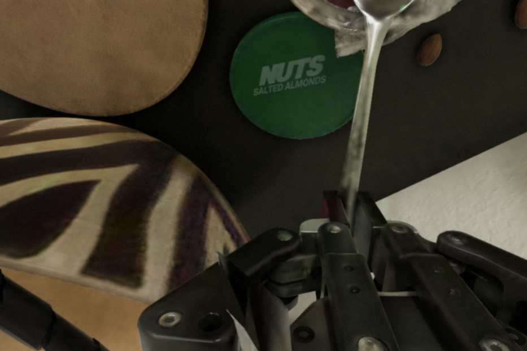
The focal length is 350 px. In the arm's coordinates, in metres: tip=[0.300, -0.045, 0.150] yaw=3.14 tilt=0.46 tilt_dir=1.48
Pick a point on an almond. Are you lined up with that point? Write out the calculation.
Almond: pixel (425, 53)
Where the gripper would land: (333, 102)
Error right in the picture ≈ 0.049 m
Error up in the picture ≈ 0.038 m
Picture right, in the arm's axes = (cos(yaw), sin(yaw)) = (cos(3.14), sin(3.14)) = (-1.000, 0.002)
Picture up, in the arm's axes = (-sin(yaw), cos(yaw)) = (-0.002, -1.000)
Move = error right × picture right + error up × picture up = 0.049 × (-1.000, 0.002) + 0.038 × (-0.002, -1.000) = (-0.049, -0.038) m
New position = tip + move = (0.300, -0.045) + (-0.049, -0.038) = (0.251, -0.083) m
Length of the move = √((-0.049)² + (-0.038)²) = 0.062 m
Lined up (within 0.02 m)? 0.062 ≥ 0.02, so no
